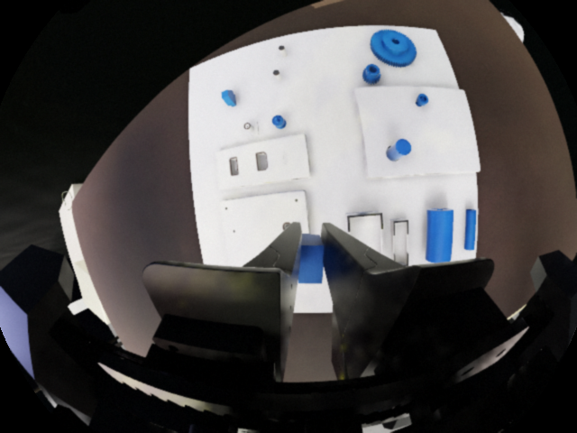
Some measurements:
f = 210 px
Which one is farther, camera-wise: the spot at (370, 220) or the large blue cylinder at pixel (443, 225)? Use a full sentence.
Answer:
Ranking the spot at (370, 220) and the large blue cylinder at pixel (443, 225) by depth, the farther comes out as the spot at (370, 220).
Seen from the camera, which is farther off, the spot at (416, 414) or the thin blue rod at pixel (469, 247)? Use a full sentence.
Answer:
Given the spot at (416, 414) and the thin blue rod at pixel (469, 247), the farther one from the lens is the thin blue rod at pixel (469, 247).
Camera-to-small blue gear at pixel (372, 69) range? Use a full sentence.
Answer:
The image puts the small blue gear at pixel (372, 69) at a depth of 7.7 in.
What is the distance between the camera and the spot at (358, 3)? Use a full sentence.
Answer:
In this image, the depth of the spot at (358, 3) is roughly 7.6 in.
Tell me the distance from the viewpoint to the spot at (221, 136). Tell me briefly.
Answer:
The spot at (221, 136) sits 10.2 in from the camera.
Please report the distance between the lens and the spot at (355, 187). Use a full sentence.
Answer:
The image puts the spot at (355, 187) at a depth of 9.1 in.
